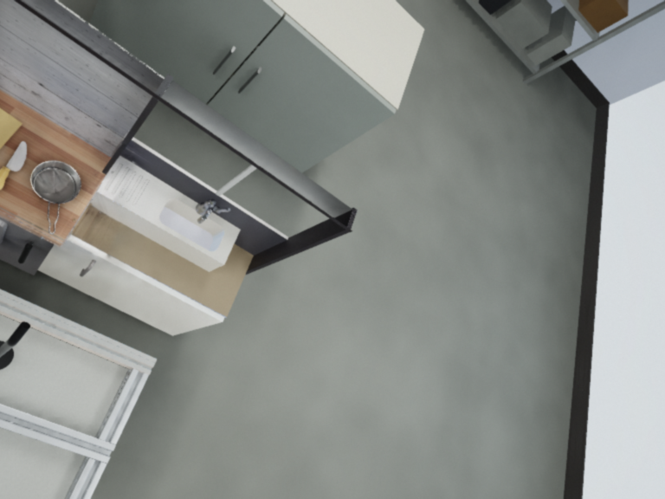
nearer of the silver metal pan located at (51,175) and the white cupboard door located at (121,294) - the silver metal pan
Distance (the silver metal pan located at (51,175), the white cupboard door located at (121,294)) - 0.4 m
farther from lens, the surface at (235,424) or the surface at (405,323) - the surface at (405,323)
depth reading for the surface at (354,361) - 2.2 m
the surface at (233,424) depth from viewpoint - 1.8 m
direct distance the surface at (235,424)–the surface at (304,374) - 0.3 m
the surface at (304,374) depth - 2.0 m
